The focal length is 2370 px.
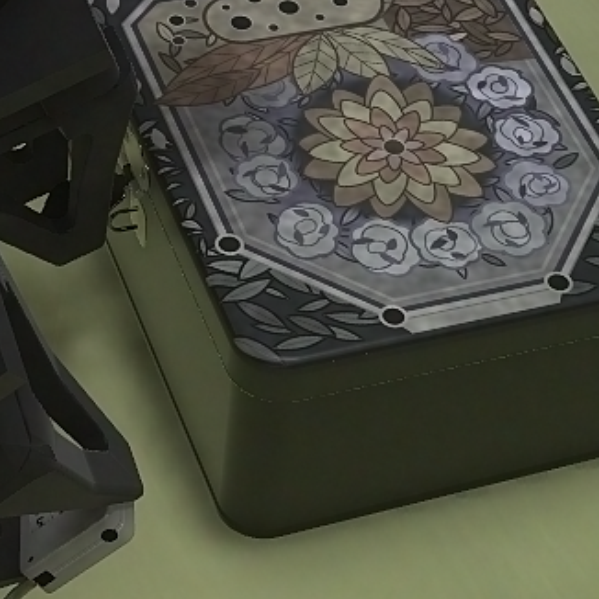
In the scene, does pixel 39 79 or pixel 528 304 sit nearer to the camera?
pixel 39 79

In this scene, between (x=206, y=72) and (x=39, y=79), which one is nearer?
(x=39, y=79)

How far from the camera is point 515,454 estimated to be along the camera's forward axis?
63.7cm

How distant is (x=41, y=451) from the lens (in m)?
0.44

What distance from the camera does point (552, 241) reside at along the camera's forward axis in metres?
0.61

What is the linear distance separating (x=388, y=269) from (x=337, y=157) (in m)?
0.04

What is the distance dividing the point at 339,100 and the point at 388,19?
0.123 feet

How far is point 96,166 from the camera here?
590mm

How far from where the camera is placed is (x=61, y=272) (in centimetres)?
68.2

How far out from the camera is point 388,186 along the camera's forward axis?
61.6cm

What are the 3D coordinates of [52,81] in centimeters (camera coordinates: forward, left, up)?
(52.6, 5.5, 4.8)

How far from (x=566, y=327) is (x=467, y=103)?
7.6 centimetres

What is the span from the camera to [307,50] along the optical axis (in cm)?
64.8

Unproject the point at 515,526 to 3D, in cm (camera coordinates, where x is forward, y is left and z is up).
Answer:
(63.5, -5.8, -6.0)

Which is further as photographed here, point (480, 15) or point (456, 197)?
point (480, 15)

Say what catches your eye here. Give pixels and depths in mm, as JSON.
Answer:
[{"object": "printed metal box", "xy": [403, 287], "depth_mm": 592}, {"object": "silver combination padlock", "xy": [65, 541], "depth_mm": 500}]

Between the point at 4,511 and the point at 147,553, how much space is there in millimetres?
172

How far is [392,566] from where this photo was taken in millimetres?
622
